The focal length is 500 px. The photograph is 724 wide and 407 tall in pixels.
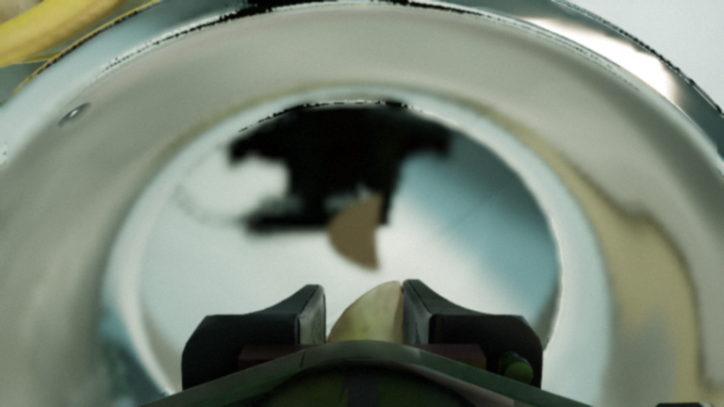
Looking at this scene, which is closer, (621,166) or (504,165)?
(621,166)

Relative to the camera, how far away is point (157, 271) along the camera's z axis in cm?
21.4

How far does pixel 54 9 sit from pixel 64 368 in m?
0.15

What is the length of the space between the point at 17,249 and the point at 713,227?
0.23 meters

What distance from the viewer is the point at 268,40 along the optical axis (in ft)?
0.49

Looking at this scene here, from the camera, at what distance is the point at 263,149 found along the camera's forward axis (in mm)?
197

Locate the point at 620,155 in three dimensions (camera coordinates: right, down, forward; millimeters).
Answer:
(90, -17, 174)

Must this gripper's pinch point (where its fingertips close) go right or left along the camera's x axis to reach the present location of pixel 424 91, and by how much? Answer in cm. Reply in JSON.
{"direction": "right", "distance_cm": 2.2}

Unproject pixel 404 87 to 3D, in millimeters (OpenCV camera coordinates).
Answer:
(16, -44, 187)

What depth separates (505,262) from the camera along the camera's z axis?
0.22m

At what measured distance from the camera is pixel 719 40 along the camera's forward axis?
0.632 feet

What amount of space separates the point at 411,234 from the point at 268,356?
0.13 meters

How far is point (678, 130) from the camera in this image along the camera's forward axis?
13.3cm

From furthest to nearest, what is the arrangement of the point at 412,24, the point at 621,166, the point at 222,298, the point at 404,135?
the point at 222,298, the point at 404,135, the point at 621,166, the point at 412,24

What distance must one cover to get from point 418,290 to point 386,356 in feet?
0.23

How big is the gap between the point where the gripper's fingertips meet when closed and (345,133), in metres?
0.07

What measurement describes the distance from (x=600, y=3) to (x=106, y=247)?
21.2 cm

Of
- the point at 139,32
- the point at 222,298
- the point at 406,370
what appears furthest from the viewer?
the point at 222,298

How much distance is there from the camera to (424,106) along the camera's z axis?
0.635 feet

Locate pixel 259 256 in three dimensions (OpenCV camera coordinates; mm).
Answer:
(-44, 23, 215)

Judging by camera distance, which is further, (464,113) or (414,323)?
(464,113)

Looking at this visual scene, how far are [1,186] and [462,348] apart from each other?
4.86 inches

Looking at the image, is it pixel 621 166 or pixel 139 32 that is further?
pixel 621 166

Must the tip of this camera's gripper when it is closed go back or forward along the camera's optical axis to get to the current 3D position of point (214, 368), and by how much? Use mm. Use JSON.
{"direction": "back", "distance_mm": 73}

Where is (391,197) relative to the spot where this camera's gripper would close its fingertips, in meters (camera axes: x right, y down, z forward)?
(0.011, -0.042, 0.030)

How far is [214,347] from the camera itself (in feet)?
0.34

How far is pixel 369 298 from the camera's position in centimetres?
17.3
